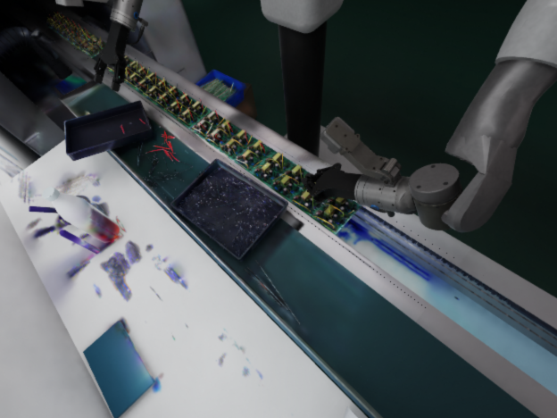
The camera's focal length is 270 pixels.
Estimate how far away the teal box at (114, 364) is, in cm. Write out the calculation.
Physical span ≈ 16.9 cm
Endpoints: (98, 337), (135, 401)
Span in pixels = sqrt((135 - 98)^2 + (401 - 337)^2) = 74 px
Distance from the camera = focal length * physical span / span in pixels = 270 * 16.9 / 74 = 61.7 cm
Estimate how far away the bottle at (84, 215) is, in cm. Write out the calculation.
Physical span ≈ 21.5 cm
Endpoints: (43, 191), (117, 235)
Span in pixels = sqrt((117 - 43)^2 + (235 - 191)^2) = 86 px
Distance from the camera = focal length * physical span / span in pixels = 270 * 21.5 / 86 = 67.5 cm
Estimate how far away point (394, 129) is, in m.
1.655
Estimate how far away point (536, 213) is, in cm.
128.8
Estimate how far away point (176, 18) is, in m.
1.391
